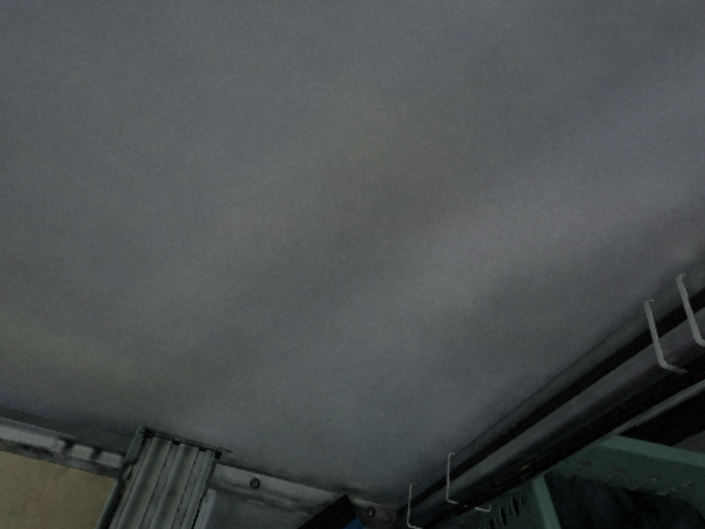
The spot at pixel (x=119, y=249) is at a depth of 36.5 cm.
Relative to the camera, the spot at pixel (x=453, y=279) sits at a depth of 33.4 cm.
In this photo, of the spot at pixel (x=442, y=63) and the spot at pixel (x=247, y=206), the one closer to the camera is the spot at pixel (x=442, y=63).
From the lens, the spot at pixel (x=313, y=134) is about 26.8 cm away.
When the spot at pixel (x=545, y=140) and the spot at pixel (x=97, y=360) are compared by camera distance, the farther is the spot at pixel (x=97, y=360).
